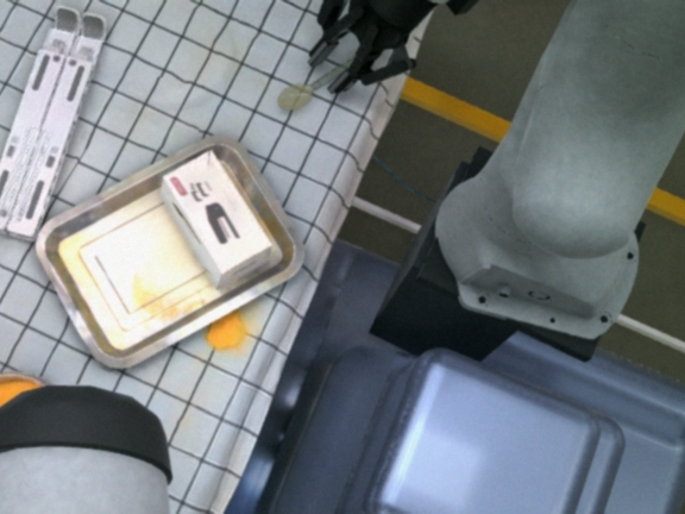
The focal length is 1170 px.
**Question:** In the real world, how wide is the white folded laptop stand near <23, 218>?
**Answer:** 6 cm

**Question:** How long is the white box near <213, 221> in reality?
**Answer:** 13 cm

